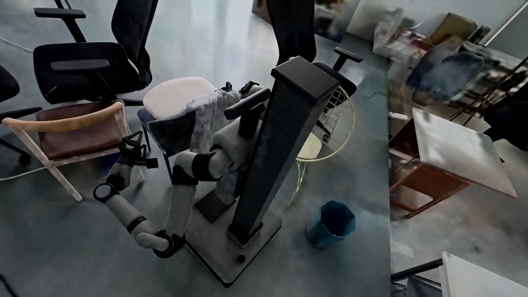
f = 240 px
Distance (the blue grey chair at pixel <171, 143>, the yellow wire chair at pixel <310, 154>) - 0.80 metres
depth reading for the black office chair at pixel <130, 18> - 1.51 metres
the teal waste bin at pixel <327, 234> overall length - 0.33 metres
